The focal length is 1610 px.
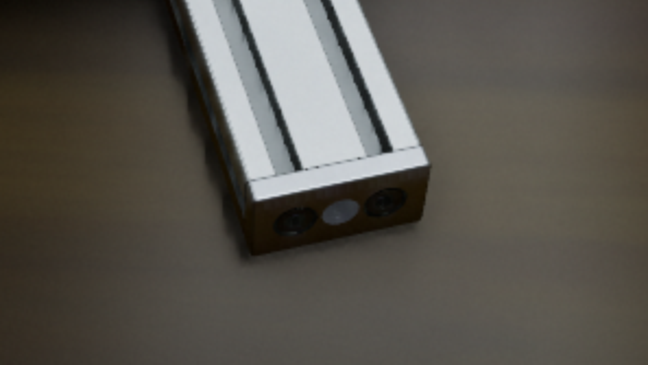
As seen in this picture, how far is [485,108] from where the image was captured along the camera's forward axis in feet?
1.866

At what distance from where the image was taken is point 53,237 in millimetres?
524

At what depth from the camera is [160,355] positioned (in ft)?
1.636

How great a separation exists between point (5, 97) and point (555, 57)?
0.643 feet

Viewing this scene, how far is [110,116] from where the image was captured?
0.557m

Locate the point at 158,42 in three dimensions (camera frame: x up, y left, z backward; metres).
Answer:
(0.050, 0.060, -0.579)

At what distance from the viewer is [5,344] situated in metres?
0.498

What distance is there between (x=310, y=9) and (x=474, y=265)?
0.109 metres

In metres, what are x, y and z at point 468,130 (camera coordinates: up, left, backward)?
(0.018, -0.050, -0.562)

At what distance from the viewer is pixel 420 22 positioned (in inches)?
23.32

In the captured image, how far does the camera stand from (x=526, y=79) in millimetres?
578

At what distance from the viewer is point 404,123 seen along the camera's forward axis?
1.717 feet

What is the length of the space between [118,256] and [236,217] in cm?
4.2
